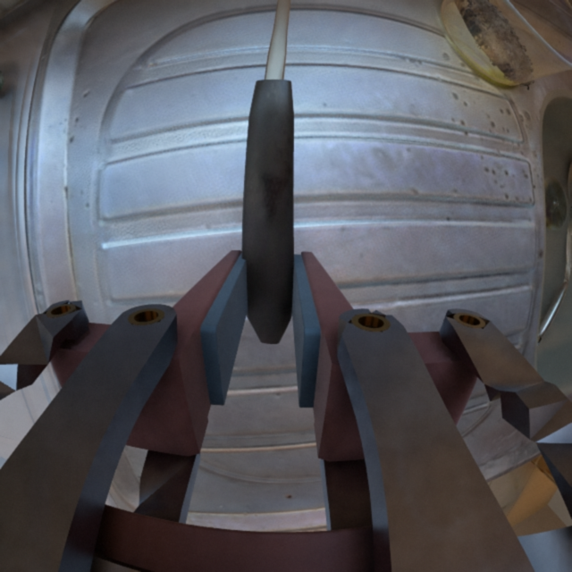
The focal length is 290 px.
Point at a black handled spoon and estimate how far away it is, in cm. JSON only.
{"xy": [272, 269], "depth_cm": 9.7}
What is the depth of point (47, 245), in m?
0.157
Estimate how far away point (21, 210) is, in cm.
15.2
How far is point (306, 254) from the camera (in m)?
0.103
